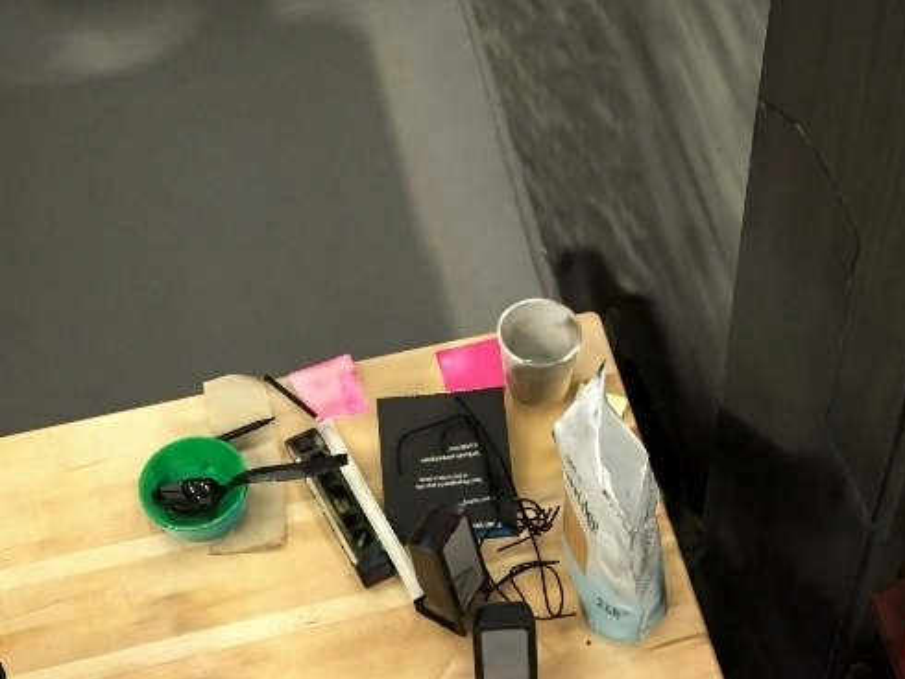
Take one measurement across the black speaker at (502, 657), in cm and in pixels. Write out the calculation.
True span ≈ 6.2 cm
Endpoints: (475, 659), (537, 656)
Span in the image = √((537 - 475)² + (659 - 656)²) = 62 px
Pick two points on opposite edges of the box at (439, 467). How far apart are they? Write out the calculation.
True span ≈ 14.4 cm
Endpoints: (382, 473), (511, 460)
Span in the image = √((511 - 382)² + (473 - 460)²) = 130 px
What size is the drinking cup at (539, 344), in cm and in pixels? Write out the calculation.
True span ≈ 12.9 cm
Endpoints: (539, 298), (539, 407)
Span in the image = 407 - 298 = 109 px
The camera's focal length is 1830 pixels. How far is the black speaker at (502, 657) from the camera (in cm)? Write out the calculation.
Distance from the camera = focal length · true span / span in the image = 1830 · 6.2 / 62 = 183.0 cm
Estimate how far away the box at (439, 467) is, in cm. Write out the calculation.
Distance from the camera = focal length · true span / span in the image = 1830 · 14.4 / 130 = 202.7 cm
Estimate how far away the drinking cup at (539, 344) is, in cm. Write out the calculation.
Distance from the camera = focal length · true span / span in the image = 1830 · 12.9 / 109 = 216.6 cm
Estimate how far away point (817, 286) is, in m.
2.112
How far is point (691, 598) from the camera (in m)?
2.006
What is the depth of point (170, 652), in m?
1.961
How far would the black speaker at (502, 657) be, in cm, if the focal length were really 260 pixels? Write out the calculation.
Distance from the camera = focal length · true span / span in the image = 260 · 6.2 / 62 = 26.0 cm
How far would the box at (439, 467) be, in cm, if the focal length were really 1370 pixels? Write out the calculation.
Distance from the camera = focal length · true span / span in the image = 1370 · 14.4 / 130 = 151.8 cm
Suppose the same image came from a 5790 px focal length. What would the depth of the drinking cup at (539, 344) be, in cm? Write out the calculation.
Distance from the camera = focal length · true span / span in the image = 5790 · 12.9 / 109 = 685.2 cm
